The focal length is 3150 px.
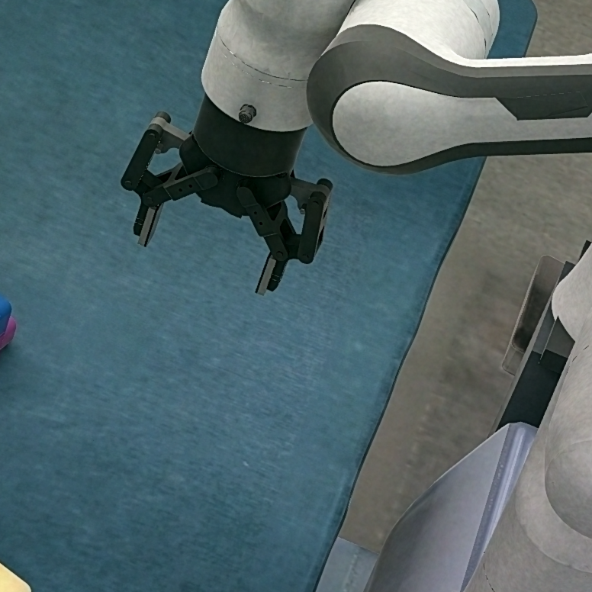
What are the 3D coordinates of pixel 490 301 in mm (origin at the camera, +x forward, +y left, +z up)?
(4053, -251, -7)

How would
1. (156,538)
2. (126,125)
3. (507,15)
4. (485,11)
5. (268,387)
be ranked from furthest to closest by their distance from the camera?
(507,15) > (126,125) > (268,387) > (156,538) > (485,11)

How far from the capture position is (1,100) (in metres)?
2.84

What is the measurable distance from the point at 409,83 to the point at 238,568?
618 millimetres

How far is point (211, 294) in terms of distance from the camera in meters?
2.73

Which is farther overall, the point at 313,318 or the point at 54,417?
the point at 313,318

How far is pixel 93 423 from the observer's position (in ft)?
8.42

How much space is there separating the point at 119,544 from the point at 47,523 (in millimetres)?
59

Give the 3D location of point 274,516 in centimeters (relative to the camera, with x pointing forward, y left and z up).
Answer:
(254.6, 1.8, -17.9)

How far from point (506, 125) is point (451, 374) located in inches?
76.11

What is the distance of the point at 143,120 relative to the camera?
2.88 metres

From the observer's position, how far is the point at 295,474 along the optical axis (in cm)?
258.9

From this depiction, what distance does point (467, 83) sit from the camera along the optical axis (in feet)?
6.55

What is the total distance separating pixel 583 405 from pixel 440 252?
2.317 feet

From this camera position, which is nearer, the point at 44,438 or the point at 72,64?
the point at 44,438

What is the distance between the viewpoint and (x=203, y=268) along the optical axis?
274.7cm

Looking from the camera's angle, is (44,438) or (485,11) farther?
(44,438)

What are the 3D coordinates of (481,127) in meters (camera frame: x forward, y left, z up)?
(2.008, -0.118, 0.108)

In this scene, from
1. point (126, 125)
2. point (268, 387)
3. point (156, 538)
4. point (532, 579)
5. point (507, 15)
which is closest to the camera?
point (532, 579)

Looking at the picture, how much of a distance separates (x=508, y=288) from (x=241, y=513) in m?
1.59

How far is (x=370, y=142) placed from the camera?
2017 millimetres

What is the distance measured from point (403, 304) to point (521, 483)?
507mm

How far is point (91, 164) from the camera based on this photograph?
2810mm
